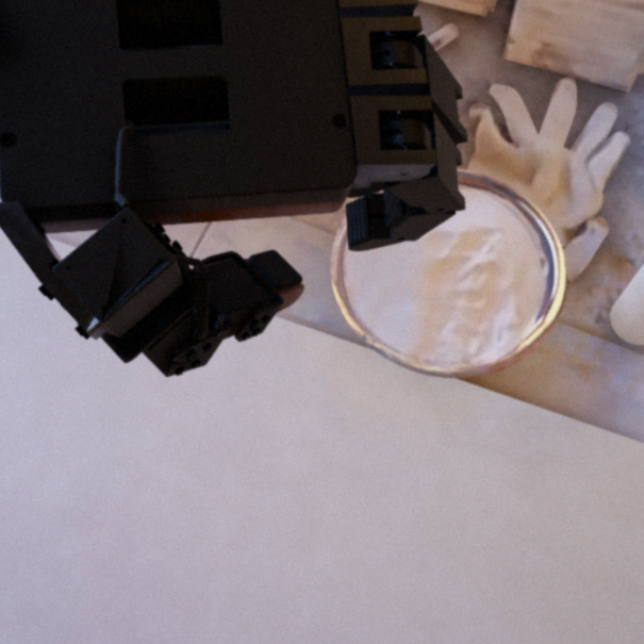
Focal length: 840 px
Input: Is point (245, 564) nearer than 15 inches to the camera or not?
Output: No.
Input: What's the z-distance of point (18, 134) from the camera?
Output: 10.9 inches.
Input: Please report the distance between the lens and point (497, 188).
Output: 22.0 inches.
Input: If I'm looking through this camera, how far away is point (148, 98)?
Output: 11.5 inches.
Input: depth from camera for point (448, 365)
Output: 20.4 inches.
Input: Need depth of point (316, 479) from the camera.
Output: 20.3 inches.
Input: Please verify whether the lens is less than 30 inches from point (610, 611).
Output: Yes.
